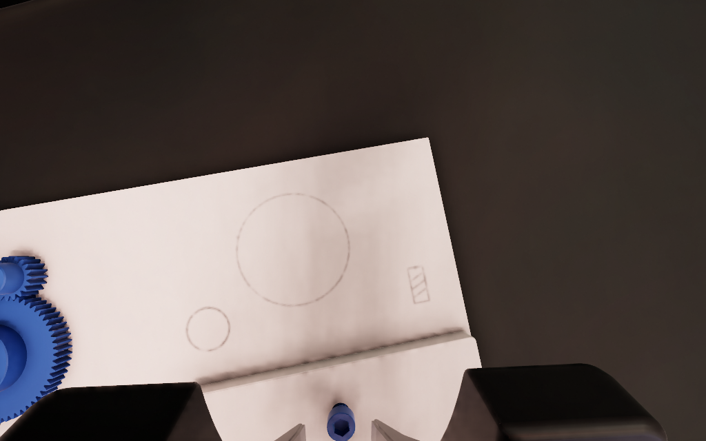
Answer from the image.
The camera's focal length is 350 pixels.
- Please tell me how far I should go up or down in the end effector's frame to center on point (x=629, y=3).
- up by 186 mm
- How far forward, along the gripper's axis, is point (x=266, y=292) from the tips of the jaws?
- ~63 mm
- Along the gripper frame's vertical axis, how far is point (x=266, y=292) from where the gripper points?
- up by 28 mm
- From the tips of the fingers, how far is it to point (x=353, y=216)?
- ~104 mm
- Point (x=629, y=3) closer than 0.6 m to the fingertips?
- yes
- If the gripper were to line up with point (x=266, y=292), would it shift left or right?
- left
